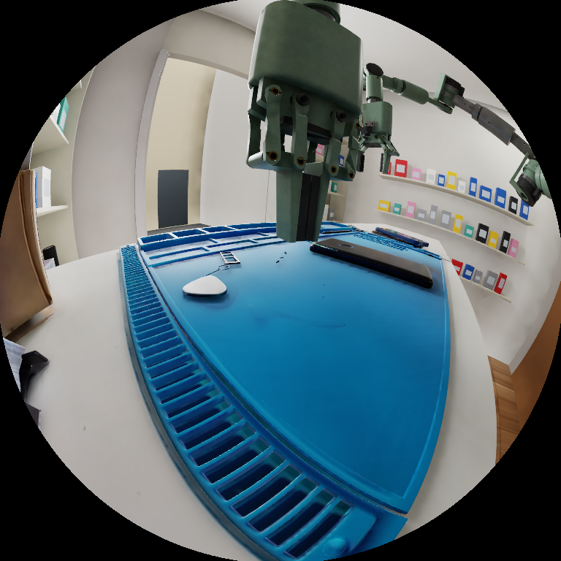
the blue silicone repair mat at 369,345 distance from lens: 3.7 inches.
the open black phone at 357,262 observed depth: 8.4 inches.
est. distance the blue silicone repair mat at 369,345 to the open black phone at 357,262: 5.5 inches.
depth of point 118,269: 6.2 inches.
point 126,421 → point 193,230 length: 11.7 inches.
